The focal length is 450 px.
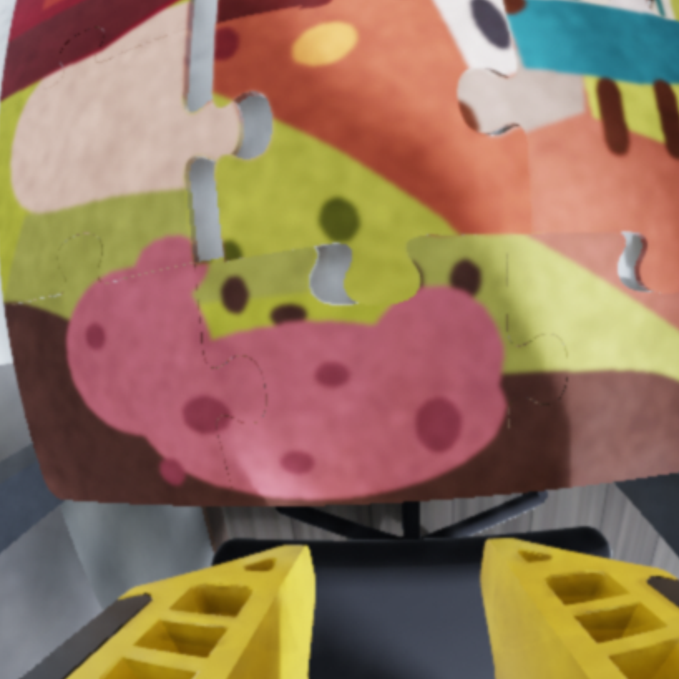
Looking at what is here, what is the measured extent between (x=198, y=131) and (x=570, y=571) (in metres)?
0.097

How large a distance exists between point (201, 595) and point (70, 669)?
0.097 feet

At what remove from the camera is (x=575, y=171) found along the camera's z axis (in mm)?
63

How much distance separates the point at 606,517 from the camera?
810mm

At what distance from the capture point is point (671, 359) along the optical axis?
65 millimetres

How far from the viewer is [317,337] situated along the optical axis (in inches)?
2.90

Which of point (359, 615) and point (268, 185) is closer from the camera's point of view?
point (268, 185)

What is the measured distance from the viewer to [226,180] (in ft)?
0.235

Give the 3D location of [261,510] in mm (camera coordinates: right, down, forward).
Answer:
(-175, 365, 915)

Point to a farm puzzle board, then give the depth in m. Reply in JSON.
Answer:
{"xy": [158, 357], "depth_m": 0.078}

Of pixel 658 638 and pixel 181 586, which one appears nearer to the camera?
pixel 658 638

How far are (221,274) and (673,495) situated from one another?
9.43 inches

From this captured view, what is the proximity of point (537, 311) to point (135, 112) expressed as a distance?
0.080 metres

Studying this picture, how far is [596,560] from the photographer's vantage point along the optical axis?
6.1cm

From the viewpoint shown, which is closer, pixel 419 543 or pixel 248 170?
pixel 248 170

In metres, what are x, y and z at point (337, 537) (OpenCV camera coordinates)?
(-0.010, 0.422, 0.901)

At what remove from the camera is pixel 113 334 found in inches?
3.12

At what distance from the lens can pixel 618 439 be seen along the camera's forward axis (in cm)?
6.9
